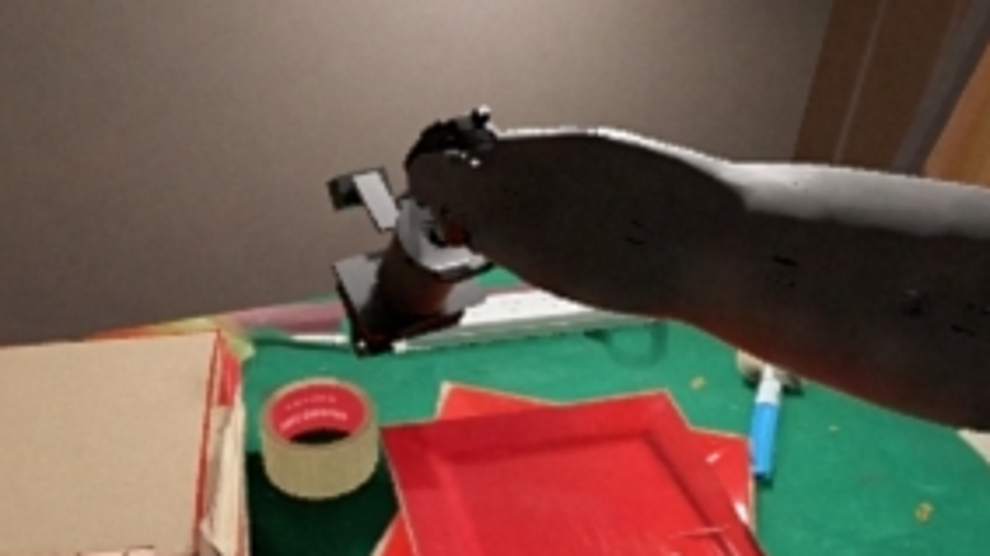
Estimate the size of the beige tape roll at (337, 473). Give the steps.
Real size: about 8.5 cm
Edge pixels: (262, 443), (373, 431)
Size in the image = sqrt((373 - 262)^2 + (443 - 431)^2) = 112 px
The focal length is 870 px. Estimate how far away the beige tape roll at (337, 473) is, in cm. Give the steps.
Distance from the camera = focal length * real size / size in the image = 870 * 8.5 / 112 = 66.0 cm
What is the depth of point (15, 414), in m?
0.637
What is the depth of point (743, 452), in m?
0.704
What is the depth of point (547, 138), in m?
0.462
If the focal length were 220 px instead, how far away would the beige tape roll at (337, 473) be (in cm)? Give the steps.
Distance from the camera = focal length * real size / size in the image = 220 * 8.5 / 112 = 16.7 cm
